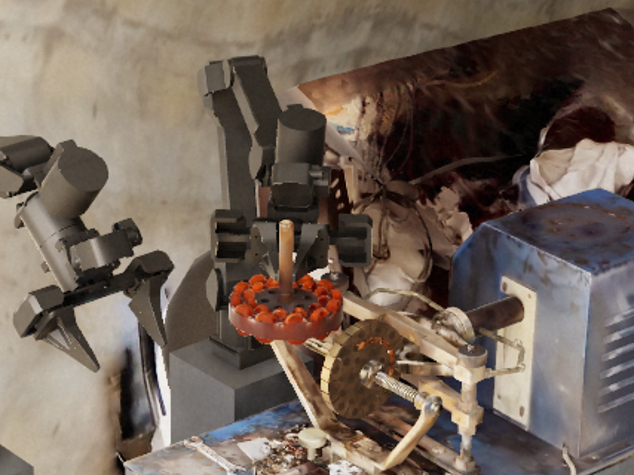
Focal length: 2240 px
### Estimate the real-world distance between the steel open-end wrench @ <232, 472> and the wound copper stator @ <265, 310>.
Approximately 0.32 metres.

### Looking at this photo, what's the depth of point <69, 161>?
Approximately 2.38 metres.

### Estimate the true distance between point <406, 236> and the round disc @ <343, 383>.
Approximately 1.00 metres.

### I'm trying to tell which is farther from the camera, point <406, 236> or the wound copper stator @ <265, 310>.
Point <406, 236>.

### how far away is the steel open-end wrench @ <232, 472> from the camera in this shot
Approximately 2.75 metres.

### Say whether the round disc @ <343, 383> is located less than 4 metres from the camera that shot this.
Yes.

